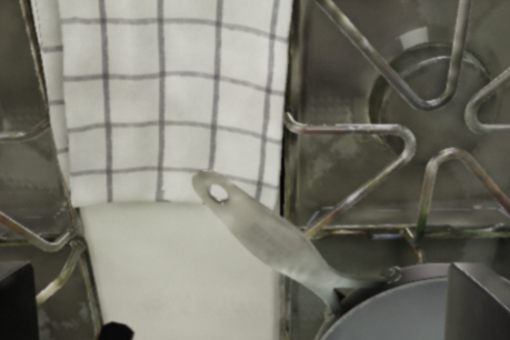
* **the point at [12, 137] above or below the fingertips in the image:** above
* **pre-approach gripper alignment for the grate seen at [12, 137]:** left: 167 millimetres, up: 12 millimetres
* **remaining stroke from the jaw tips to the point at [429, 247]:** 350 millimetres
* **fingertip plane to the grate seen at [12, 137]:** 243 millimetres
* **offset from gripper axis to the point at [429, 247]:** right: 163 millimetres, down: 101 millimetres
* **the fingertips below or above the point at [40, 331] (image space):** above
